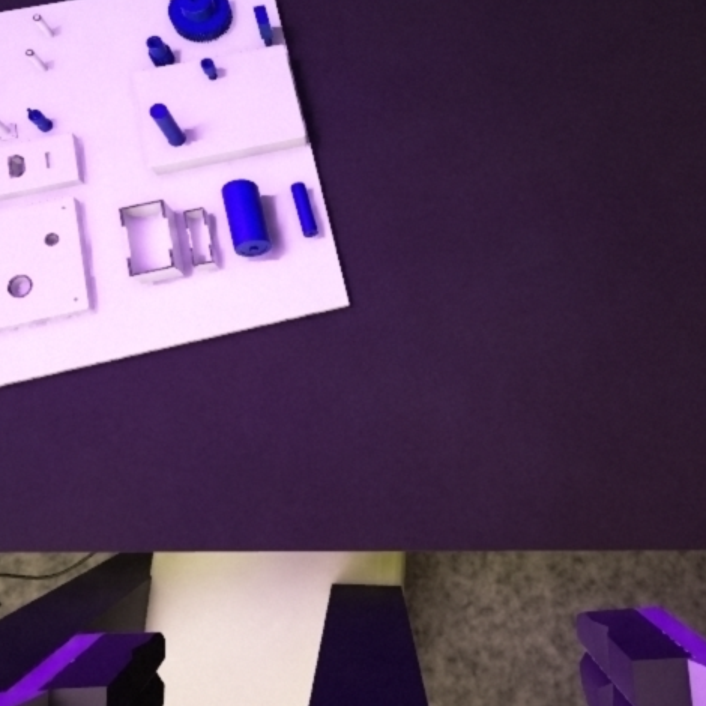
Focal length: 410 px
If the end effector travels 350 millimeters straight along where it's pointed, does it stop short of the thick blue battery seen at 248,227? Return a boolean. false
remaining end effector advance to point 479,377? approx. 293 millimeters
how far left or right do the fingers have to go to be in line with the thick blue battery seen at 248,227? left: 105 millimeters
